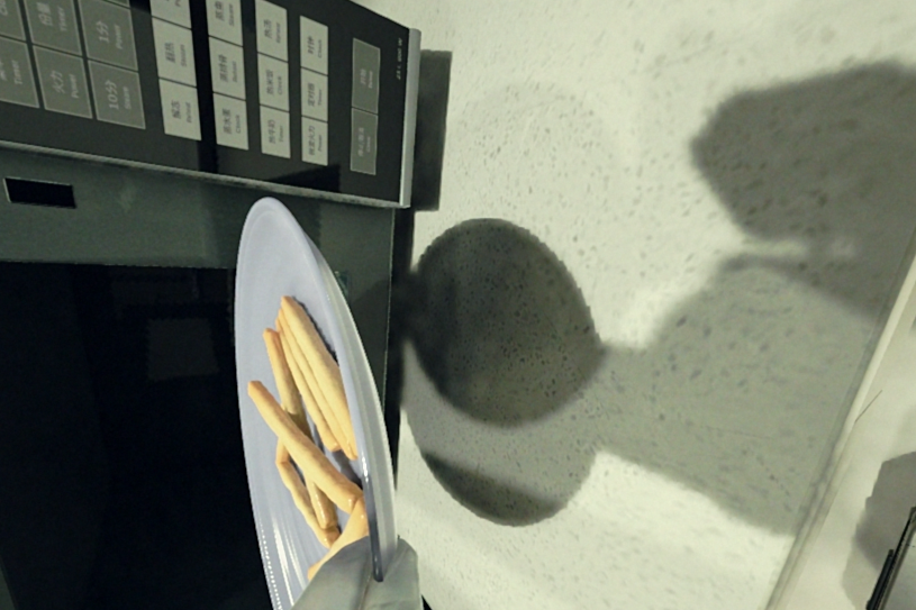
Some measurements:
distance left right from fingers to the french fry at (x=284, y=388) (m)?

Left: 0.054 metres.

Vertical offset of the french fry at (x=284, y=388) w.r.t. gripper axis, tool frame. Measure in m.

Up: 0.026 metres.

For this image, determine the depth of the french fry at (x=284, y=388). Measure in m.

0.155 metres.

